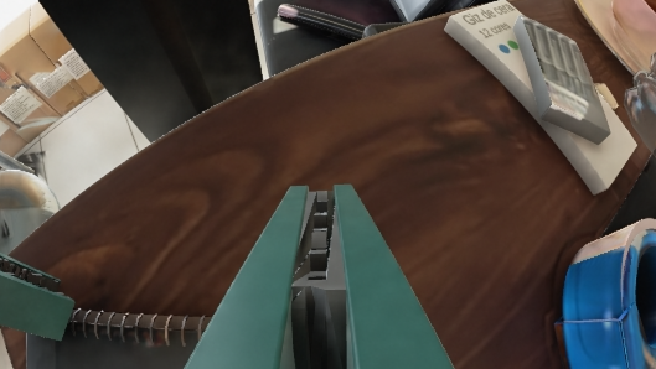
[request] Could you work out the full three-part move from my fingertips to the point at 72,286?
[reply] Should be 153 mm left, 64 mm down and 70 mm forward.
[request] Going by the picture from the wrist, should the gripper shift up or shift down to point at the pale pink bowl at 635,31?
[reply] Needs to go up.
[request] sideways move needed to align with the blue tape dispenser at 639,285?
[reply] Something like 209 mm right.
[request] Does reaching the white crayon box at 594,161 mean moving the hand left or right?
[reply] Right, I think.
[request] Am I to the right of the pale pink bowl at 635,31, meaning I should slide left?
[reply] no
[request] Find how much the blue tape dispenser at 639,285 is above or below the end effector axis, per the wrist camera.
[reply] A correction of 55 mm down.
